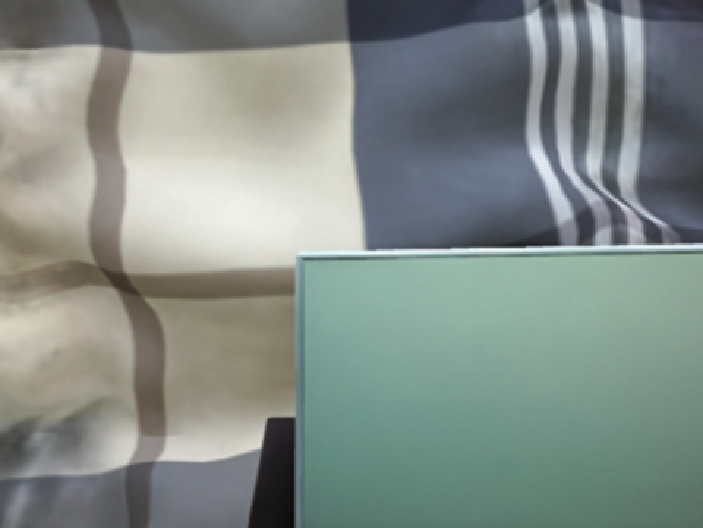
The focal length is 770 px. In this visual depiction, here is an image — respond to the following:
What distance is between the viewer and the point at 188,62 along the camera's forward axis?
0.248 m

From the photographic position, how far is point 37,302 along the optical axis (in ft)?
0.816

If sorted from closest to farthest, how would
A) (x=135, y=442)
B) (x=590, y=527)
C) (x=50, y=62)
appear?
(x=590, y=527) < (x=50, y=62) < (x=135, y=442)

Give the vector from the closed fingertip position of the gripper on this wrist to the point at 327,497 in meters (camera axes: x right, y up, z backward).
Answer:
(0.000, 0.008, 0.032)

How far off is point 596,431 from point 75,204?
200 millimetres

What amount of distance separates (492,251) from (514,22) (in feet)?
0.602

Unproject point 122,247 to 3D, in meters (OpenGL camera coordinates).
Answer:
(-0.072, 0.005, -0.241)

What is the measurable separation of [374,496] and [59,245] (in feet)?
0.628

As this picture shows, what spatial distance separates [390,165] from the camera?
24.2 centimetres

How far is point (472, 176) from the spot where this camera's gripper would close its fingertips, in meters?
0.146

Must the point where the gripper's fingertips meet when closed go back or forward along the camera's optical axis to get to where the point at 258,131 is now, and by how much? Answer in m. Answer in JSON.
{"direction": "forward", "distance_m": 0.138}

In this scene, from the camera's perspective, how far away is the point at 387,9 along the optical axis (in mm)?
245

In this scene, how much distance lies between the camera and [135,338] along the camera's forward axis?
25.4 centimetres

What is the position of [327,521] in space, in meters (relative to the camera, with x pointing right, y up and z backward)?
(-0.002, -0.026, -0.079)

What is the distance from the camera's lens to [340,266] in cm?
8.1

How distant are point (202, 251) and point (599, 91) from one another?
0.135 metres

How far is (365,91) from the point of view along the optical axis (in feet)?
0.808

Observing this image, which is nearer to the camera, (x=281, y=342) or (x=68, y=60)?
(x=68, y=60)

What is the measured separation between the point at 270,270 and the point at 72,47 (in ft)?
0.310

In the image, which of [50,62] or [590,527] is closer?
[590,527]

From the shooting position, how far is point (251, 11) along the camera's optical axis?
0.237 m

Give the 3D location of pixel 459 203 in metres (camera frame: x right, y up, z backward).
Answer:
(0.032, 0.018, -0.235)

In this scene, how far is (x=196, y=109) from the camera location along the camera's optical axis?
249 mm

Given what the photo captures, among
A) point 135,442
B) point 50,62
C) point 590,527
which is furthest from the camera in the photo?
point 135,442

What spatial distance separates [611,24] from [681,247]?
195mm

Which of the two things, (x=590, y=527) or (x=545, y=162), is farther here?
(x=545, y=162)

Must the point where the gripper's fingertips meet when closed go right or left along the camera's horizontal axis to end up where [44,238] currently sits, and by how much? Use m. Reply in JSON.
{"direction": "left", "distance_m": 0.094}
